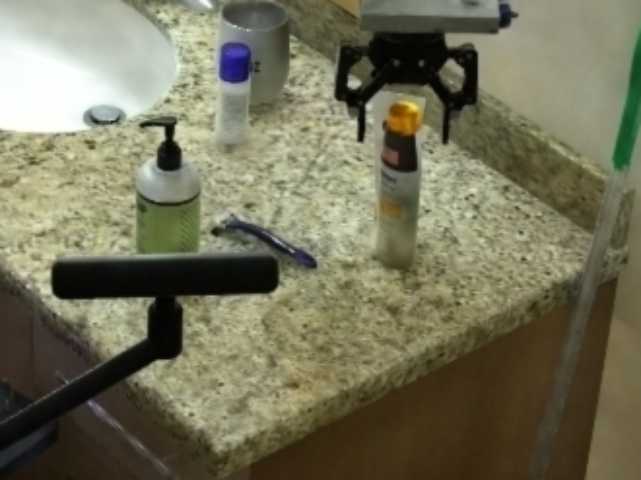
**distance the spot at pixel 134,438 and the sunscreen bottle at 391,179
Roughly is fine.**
0.4 m

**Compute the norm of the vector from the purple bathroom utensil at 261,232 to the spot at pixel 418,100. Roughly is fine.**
0.2 m

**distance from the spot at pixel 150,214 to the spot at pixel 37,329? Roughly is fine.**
0.2 m

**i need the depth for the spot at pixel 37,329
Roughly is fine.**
2.4 m

